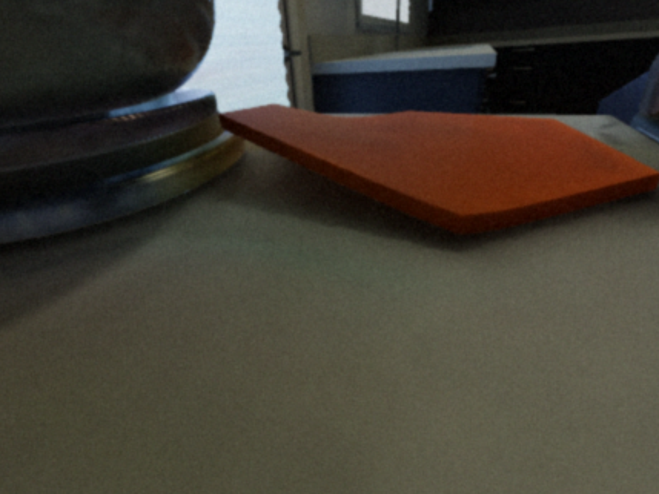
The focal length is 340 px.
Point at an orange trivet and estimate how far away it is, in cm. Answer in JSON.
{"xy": [489, 157], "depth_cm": 14.8}
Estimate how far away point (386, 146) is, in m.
0.167
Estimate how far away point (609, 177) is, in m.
0.119
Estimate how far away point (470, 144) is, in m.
0.167
